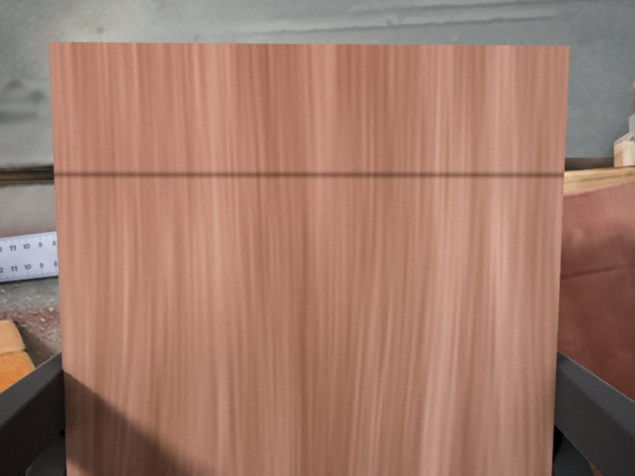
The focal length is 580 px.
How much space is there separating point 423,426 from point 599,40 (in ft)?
1.156

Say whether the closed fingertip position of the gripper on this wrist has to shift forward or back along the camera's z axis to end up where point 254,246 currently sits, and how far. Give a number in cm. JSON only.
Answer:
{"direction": "back", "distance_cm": 1.8}

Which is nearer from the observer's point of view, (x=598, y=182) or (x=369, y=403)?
(x=369, y=403)

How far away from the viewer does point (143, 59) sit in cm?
8.8

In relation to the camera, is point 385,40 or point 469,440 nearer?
point 469,440

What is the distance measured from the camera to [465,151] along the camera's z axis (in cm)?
9.1

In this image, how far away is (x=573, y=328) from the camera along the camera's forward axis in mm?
172

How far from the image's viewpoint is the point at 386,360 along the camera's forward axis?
0.094 metres

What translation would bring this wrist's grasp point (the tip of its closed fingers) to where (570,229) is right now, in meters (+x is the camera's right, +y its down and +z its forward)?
(0.077, -0.027, 0.064)

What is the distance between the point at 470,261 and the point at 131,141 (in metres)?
0.057

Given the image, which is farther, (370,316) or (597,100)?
(597,100)

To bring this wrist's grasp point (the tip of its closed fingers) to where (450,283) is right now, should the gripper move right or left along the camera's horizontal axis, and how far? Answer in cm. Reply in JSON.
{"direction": "right", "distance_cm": 2.2}

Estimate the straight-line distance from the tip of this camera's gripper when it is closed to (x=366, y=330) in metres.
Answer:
0.021

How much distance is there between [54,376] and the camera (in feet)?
0.295

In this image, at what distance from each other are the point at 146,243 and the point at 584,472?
0.081 metres

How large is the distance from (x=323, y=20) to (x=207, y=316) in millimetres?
337

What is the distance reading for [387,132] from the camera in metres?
0.091

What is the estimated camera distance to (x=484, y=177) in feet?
0.301

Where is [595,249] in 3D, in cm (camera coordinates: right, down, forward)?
(8.3, 0.3, 17.3)

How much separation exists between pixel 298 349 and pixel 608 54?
35.6 centimetres

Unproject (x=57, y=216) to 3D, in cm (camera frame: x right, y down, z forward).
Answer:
(-4.1, -0.3, 9.0)

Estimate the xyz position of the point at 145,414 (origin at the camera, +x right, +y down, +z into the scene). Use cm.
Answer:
(-2.8, 2.9, 9.4)

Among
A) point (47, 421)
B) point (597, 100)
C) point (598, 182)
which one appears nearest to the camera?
point (47, 421)

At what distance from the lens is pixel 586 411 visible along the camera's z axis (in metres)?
0.085

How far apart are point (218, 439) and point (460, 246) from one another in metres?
0.050

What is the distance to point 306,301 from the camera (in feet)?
0.304

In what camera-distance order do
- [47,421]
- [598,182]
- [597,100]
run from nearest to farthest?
[47,421] → [598,182] → [597,100]
